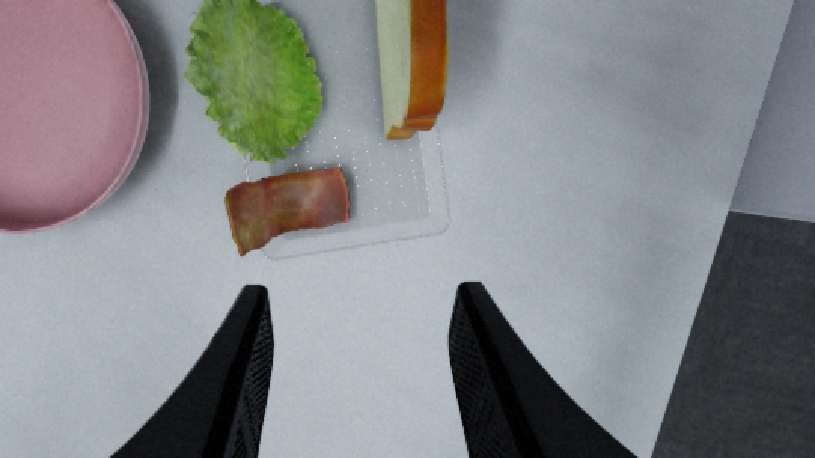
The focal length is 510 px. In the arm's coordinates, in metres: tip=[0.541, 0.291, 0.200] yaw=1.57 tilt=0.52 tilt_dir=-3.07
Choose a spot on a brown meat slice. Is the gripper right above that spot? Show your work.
Brown meat slice: at (283, 196)
Where the gripper would land: (366, 213)
Error right in the image ≈ -0.062 m
Error up in the image ≈ 0.014 m
Image right, in the arm's axes = (cos(yaw), sin(yaw)) = (cos(1.57), sin(1.57)) = (0.001, 1.000)
Image up, in the arm's axes = (-sin(yaw), cos(yaw)) = (-1.000, 0.001)
Move = error right × image right + error up × image up = -0.062 × (0.001, 1.000) + 0.014 × (-1.000, 0.001) = (-0.014, -0.062) m
New position = tip + move = (0.541, 0.291) + (-0.014, -0.062) = (0.527, 0.229) m
Distance to move = √((-0.014)² + (-0.062)²) = 0.064 m
Lined up (within 0.02 m)? 0.064 ≥ 0.02, so no
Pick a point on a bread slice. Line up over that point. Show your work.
Bread slice: at (419, 92)
Where the gripper would land: (366, 213)
Error right in the image ≈ 0.028 m
Error up in the image ≈ 0.074 m
Image right, in the arm's axes = (cos(yaw), sin(yaw)) = (cos(1.57), sin(1.57)) = (0.001, 1.000)
Image up, in the arm's axes = (-sin(yaw), cos(yaw)) = (-1.000, 0.001)
Move = error right × image right + error up × image up = 0.028 × (0.001, 1.000) + 0.074 × (-1.000, 0.001) = (-0.074, 0.028) m
New position = tip + move = (0.541, 0.291) + (-0.074, 0.028) = (0.467, 0.319) m
Distance to move = √((-0.074)² + 0.028²) = 0.079 m
Lined up already (within 0.02 m)? 0.079 ≥ 0.02, so no
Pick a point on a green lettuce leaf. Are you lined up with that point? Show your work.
Green lettuce leaf: at (253, 45)
Where the gripper would land: (366, 213)
Error right in the image ≈ -0.078 m
Error up in the image ≈ 0.120 m
Image right, in the arm's axes = (cos(yaw), sin(yaw)) = (cos(1.57), sin(1.57)) = (0.001, 1.000)
Image up, in the arm's axes = (-sin(yaw), cos(yaw)) = (-1.000, 0.001)
Move = error right × image right + error up × image up = -0.078 × (0.001, 1.000) + 0.120 × (-1.000, 0.001) = (-0.120, -0.078) m
New position = tip + move = (0.541, 0.291) + (-0.120, -0.078) = (0.421, 0.213) m
Distance to move = √((-0.120)² + (-0.078)²) = 0.143 m
Lined up (within 0.02 m)? 0.143 ≥ 0.02, so no
